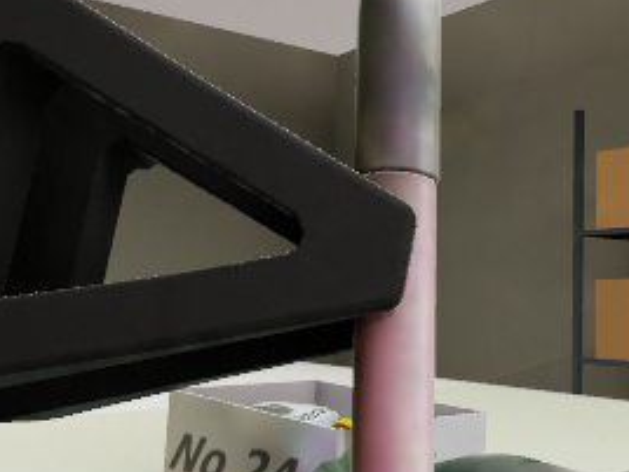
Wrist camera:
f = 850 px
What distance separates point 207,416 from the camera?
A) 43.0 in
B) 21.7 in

A) 43.0 in

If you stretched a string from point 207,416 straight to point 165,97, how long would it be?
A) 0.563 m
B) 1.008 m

B) 1.008 m

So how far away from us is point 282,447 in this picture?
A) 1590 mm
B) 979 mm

B) 979 mm

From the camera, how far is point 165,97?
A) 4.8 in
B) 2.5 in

A) 4.8 in

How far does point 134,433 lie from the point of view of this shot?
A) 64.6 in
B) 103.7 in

A) 64.6 in

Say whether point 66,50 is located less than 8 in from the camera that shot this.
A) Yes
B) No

A) Yes

